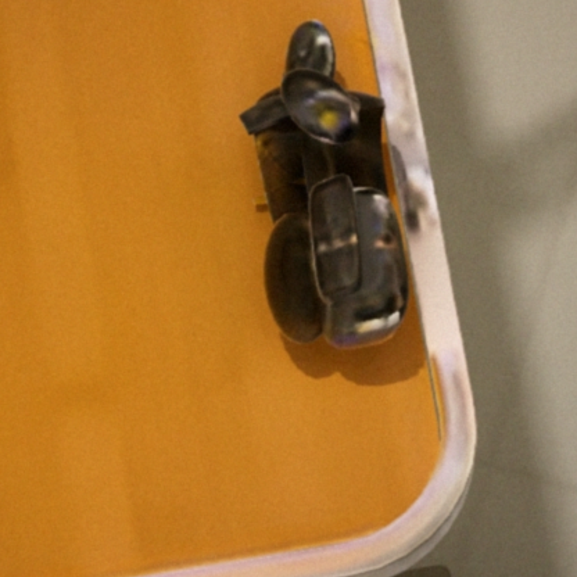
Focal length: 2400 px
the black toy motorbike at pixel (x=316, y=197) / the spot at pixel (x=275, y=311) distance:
3.9 centimeters
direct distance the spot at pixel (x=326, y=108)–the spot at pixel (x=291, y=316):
6.8 centimeters
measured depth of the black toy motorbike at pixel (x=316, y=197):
73.0 centimeters
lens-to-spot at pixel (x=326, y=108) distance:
71.4 centimeters
